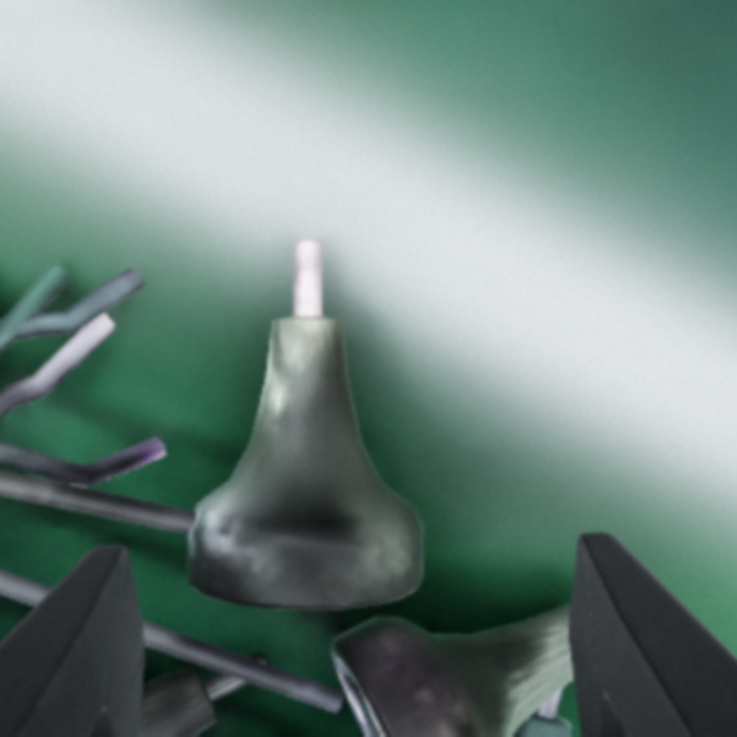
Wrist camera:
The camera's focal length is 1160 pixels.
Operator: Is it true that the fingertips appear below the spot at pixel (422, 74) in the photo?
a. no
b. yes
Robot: b
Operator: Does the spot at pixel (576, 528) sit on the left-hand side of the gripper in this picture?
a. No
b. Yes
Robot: a
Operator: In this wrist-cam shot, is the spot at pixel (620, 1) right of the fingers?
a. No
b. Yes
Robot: b
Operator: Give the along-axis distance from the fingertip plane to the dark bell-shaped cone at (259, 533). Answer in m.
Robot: 0.008 m.
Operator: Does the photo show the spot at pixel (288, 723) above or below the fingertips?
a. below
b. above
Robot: a
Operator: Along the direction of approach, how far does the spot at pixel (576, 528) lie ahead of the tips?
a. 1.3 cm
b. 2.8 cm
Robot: b
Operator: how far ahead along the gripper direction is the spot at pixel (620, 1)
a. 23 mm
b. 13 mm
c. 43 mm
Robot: c
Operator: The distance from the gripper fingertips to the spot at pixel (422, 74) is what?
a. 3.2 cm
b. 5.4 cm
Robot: b
